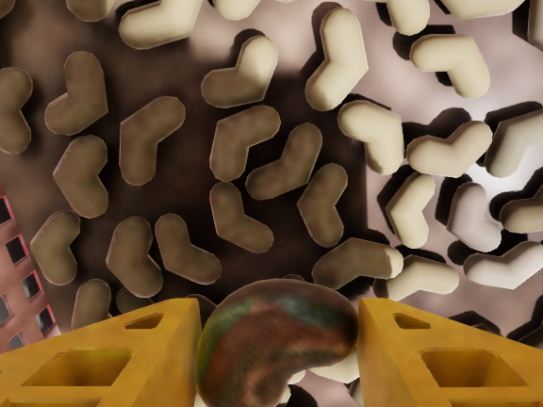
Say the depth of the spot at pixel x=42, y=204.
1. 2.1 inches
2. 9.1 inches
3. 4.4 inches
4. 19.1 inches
3
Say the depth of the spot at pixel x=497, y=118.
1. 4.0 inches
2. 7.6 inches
1
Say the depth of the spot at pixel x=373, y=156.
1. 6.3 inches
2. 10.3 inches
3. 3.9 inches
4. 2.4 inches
3
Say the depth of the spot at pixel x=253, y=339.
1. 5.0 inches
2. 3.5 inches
2
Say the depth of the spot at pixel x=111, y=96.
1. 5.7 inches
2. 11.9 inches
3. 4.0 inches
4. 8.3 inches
3
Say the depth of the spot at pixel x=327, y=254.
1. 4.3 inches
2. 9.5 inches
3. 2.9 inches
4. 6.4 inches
1
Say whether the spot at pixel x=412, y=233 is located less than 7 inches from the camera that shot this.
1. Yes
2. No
1
